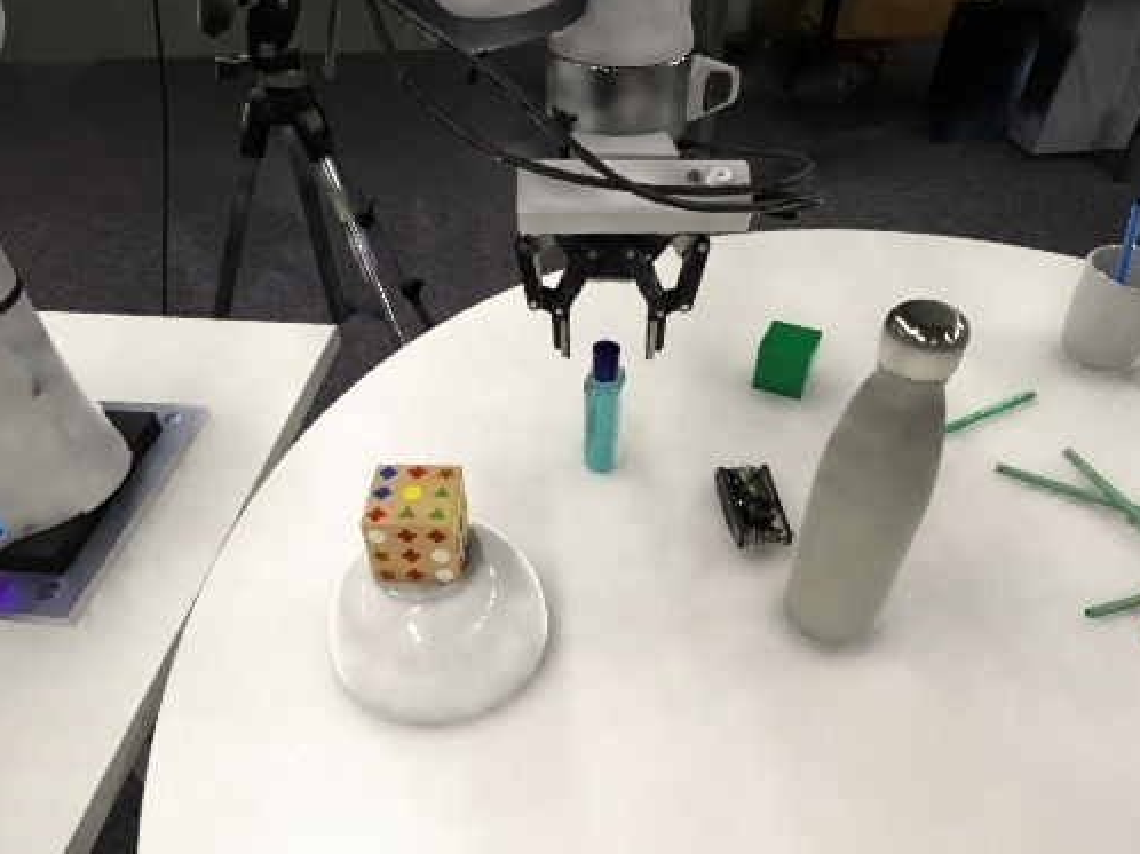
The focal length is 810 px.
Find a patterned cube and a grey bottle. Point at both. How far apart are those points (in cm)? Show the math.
Patterned cube: pixel (406, 525), depth ≈ 47.4 cm
Grey bottle: pixel (861, 454), depth ≈ 46.0 cm
Difference across the image ≈ 26.6 cm
Depth difference = 47.4 − 46.0 = 1.4 cm
Total distance = √(difference across the image² + depth difference²) = √(26.6² + 1.4²) = 26.6 cm
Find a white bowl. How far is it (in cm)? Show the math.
Pixel: (438, 653)
Opposite edges: (332, 652), (542, 598)
Apparent span = √((542 − 332)² + (652 − 598)²) = 217 px
Actual span ≈ 14.4 cm
Depth = focal length × actual span / apparent span = 810 × 14.4 / 217 = 53.8 cm
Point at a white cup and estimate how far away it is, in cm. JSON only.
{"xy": [1095, 326], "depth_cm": 77.3}
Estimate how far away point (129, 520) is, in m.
0.65
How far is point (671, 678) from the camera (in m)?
0.56
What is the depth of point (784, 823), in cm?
48.6
